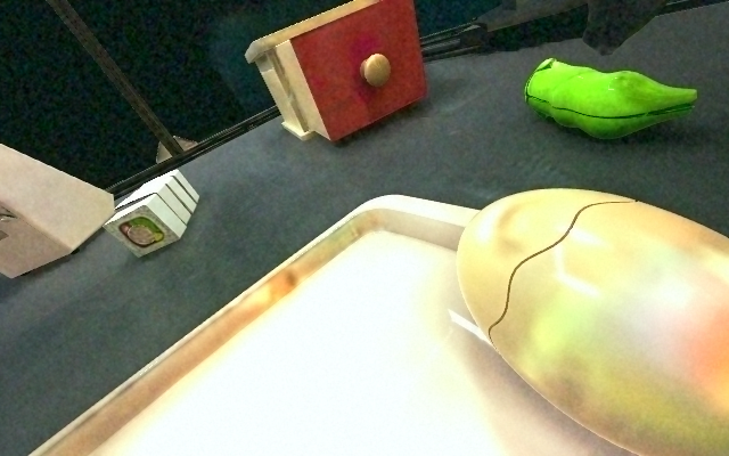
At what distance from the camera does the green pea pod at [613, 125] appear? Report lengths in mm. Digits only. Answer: 126
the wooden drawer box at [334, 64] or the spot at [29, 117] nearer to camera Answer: wooden drawer box at [334, 64]
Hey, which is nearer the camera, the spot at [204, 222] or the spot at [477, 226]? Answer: spot at [477, 226]
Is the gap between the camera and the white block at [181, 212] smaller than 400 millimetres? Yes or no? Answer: yes
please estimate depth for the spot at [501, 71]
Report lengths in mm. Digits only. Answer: 291
